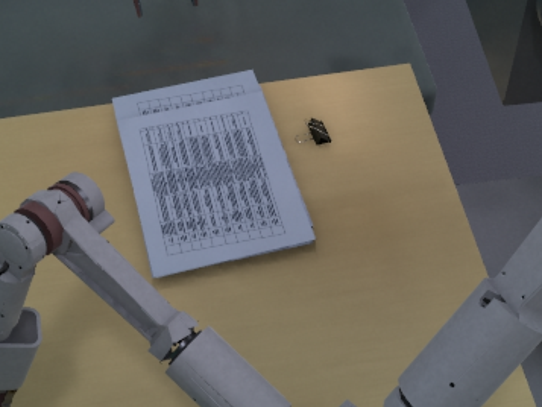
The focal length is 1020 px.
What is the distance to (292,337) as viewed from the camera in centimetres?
127.6

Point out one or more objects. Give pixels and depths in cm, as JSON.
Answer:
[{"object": "printed sheet", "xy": [198, 179], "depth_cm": 140.6}, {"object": "black binder clip", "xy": [316, 128], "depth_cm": 146.5}]

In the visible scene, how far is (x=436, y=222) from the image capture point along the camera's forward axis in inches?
54.33

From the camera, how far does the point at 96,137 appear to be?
148.7cm

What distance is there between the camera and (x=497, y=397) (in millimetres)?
1219

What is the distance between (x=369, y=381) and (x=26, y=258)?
1.784 ft

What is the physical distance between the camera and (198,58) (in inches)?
78.56

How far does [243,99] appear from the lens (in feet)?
4.912

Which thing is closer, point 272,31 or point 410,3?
point 272,31

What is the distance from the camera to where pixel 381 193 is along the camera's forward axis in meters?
1.412

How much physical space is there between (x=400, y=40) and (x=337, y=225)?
2.448 ft

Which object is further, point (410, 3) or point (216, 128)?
point (410, 3)

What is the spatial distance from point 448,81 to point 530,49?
5.142 feet

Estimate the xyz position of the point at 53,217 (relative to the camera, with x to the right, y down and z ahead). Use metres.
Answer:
(-0.179, 0.012, 0.841)

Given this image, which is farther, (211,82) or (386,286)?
(211,82)

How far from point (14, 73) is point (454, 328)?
137.8 centimetres

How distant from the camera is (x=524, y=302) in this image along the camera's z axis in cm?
78.8

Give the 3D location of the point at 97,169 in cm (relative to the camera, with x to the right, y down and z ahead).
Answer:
(-24.6, -4.9, 145.0)
